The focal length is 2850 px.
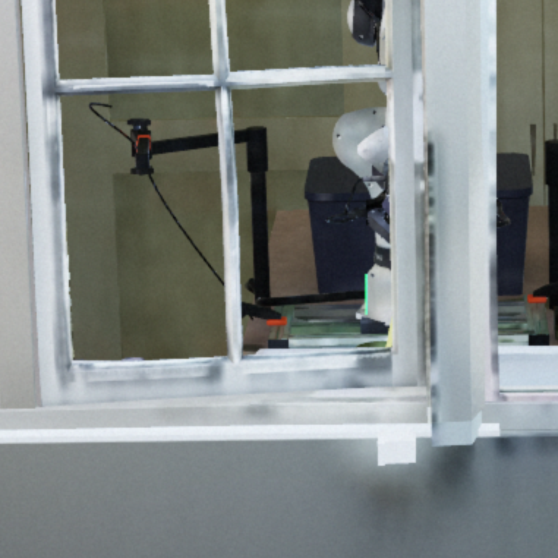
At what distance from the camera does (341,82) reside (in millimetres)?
4161

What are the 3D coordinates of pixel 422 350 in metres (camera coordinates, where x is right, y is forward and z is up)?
(0.214, 4.250, -0.107)

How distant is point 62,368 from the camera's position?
4.209 m

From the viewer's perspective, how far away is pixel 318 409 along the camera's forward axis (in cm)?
417.8

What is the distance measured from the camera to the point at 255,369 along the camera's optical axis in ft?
13.892

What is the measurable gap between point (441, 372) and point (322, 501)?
0.278 metres

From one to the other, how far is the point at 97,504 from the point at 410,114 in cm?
73.5

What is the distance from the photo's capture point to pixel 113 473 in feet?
13.737

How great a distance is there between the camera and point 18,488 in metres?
4.202

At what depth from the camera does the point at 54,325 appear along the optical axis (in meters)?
4.194

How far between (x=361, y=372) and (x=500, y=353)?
0.265m

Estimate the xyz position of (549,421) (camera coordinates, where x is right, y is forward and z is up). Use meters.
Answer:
(0.396, 4.155, -0.208)

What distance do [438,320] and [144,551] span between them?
573mm

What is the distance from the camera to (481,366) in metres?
4.127

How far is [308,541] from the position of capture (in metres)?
4.190

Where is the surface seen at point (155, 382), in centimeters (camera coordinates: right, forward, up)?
(-18.2, 422.6, -15.4)
